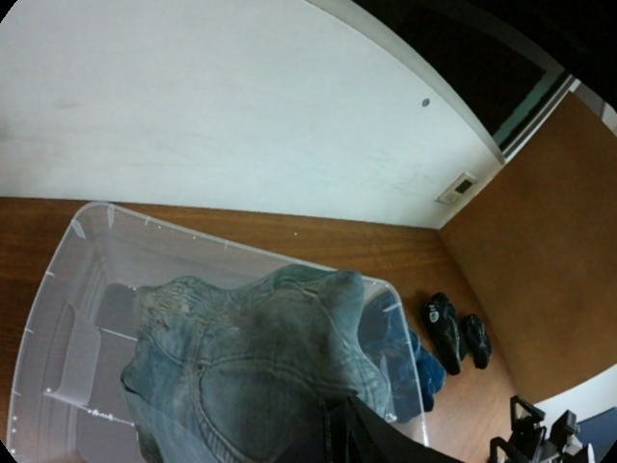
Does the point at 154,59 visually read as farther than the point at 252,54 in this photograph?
No

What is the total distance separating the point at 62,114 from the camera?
7.33 inches

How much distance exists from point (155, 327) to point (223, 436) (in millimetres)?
116

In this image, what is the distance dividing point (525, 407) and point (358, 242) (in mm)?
499

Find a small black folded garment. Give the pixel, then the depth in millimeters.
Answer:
(475, 331), 554 millimeters

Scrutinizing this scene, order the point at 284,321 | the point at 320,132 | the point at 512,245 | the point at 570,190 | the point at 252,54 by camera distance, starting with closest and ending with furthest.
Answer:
the point at 284,321 → the point at 252,54 → the point at 320,132 → the point at 570,190 → the point at 512,245

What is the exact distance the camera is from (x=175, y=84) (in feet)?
0.780

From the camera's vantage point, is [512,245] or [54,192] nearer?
[54,192]

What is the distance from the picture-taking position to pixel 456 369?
1.460ft

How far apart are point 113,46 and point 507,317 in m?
1.145

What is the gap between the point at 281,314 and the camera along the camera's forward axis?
11.7 cm

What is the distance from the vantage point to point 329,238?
547 mm

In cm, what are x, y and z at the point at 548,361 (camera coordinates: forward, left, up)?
(50.7, -80.0, -43.3)

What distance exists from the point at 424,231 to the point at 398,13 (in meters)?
0.712

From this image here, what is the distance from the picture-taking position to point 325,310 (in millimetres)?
102

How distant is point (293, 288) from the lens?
0.115m

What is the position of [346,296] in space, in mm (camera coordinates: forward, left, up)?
(101, -15, -26)

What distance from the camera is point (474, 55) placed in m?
0.363
